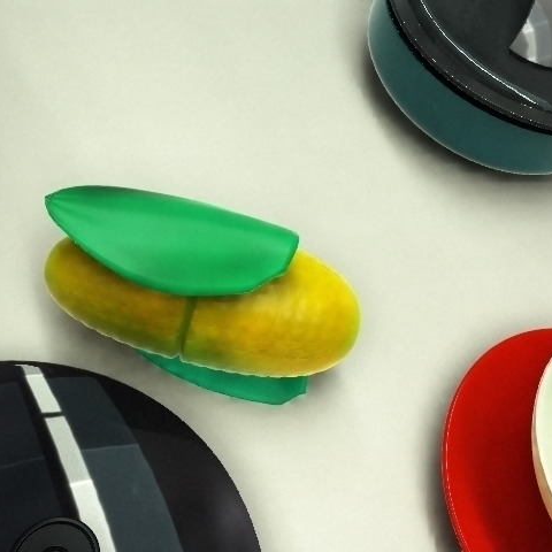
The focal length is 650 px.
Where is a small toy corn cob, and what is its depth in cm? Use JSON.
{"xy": [153, 288], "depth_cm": 14.6}
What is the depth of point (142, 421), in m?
0.160
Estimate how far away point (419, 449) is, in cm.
18.6
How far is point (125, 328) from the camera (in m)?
0.154
